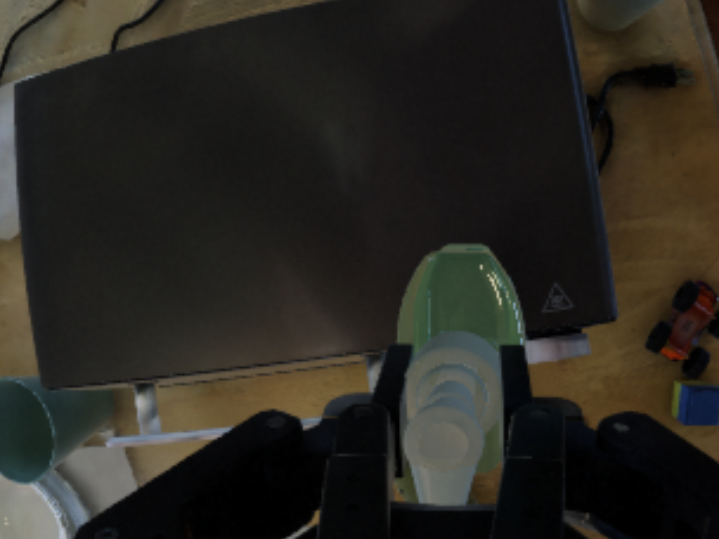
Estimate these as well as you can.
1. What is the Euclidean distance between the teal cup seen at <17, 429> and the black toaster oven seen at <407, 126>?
Close to 44.3 centimetres.
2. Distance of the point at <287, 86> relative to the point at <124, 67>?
Around 10.9 centimetres.
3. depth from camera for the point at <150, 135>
Close to 37.9 centimetres.
